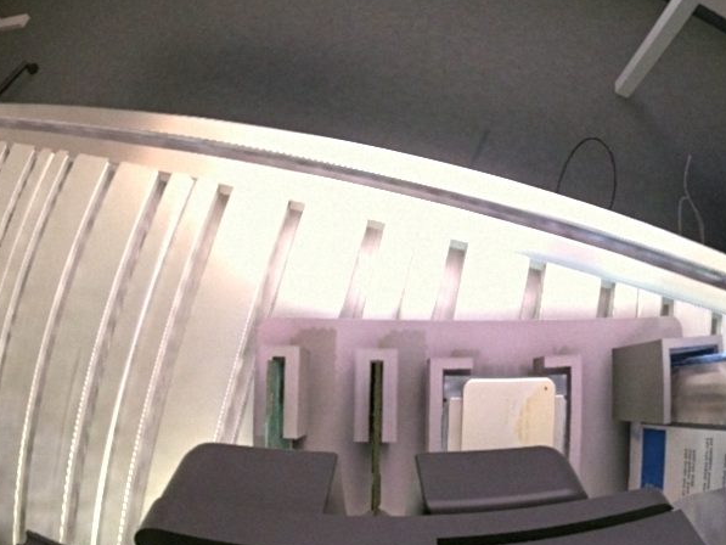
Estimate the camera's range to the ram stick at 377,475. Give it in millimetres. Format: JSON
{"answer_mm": 128}
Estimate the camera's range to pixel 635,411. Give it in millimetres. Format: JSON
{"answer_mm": 145}
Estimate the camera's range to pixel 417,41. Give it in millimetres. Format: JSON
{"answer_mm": 1239}
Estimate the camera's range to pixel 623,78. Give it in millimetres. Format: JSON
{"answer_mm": 1120}
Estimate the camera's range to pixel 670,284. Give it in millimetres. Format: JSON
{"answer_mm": 185}
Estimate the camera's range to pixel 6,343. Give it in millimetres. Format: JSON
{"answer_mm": 199}
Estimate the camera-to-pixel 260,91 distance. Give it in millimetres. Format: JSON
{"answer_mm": 1207}
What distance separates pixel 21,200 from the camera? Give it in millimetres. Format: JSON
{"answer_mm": 213}
